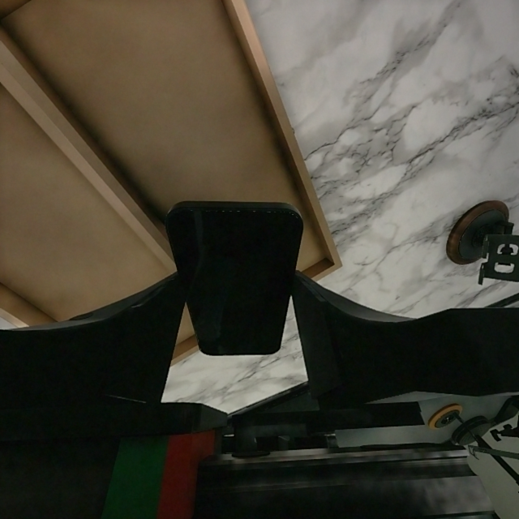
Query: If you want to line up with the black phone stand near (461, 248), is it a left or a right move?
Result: Right.
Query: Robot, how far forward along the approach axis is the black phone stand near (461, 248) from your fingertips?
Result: ~10.1 centimetres.
